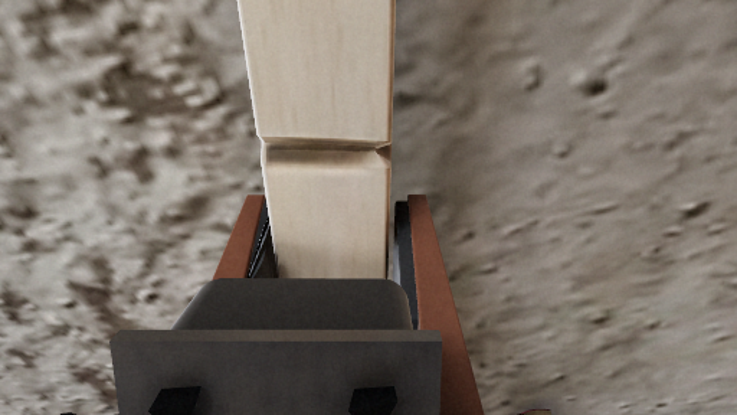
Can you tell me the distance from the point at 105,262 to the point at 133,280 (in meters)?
0.01

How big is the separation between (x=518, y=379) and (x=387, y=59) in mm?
168

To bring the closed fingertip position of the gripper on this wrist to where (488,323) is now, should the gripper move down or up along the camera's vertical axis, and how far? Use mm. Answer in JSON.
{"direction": "down", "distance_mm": 34}

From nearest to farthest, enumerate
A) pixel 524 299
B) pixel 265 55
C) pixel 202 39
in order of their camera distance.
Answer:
pixel 265 55 → pixel 202 39 → pixel 524 299

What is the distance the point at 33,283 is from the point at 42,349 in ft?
0.12

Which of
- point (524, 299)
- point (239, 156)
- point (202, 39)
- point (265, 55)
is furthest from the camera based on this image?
point (524, 299)

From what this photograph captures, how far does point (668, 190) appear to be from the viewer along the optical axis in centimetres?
16.1

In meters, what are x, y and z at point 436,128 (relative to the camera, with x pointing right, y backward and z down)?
(0.018, -0.148, -0.021)

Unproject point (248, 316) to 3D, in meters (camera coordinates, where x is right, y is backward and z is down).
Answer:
(-0.011, -0.052, 0.010)

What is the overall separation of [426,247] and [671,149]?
0.275 ft

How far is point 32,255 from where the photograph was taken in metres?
0.18

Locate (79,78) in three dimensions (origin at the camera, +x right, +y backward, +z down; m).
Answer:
(-0.073, -0.139, -0.033)

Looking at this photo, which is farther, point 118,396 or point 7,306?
point 7,306

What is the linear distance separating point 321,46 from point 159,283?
12.5 cm

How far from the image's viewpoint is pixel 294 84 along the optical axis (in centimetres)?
9.5

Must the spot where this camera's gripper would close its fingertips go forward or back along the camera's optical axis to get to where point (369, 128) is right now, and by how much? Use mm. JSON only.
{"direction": "back", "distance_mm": 37}

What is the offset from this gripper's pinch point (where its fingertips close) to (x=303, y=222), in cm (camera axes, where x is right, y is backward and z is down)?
(-0.6, 2.3, -0.5)

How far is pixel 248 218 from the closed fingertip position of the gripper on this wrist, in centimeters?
2.5

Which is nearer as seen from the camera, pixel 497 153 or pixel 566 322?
pixel 497 153

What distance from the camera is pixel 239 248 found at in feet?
0.38

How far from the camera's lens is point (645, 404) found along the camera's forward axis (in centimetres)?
23.0

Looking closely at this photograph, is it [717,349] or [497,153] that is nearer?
[497,153]

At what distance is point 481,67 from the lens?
137mm

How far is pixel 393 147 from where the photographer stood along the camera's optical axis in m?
0.15

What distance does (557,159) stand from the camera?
0.15m

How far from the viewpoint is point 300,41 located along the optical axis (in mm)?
90

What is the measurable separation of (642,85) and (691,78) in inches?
0.47
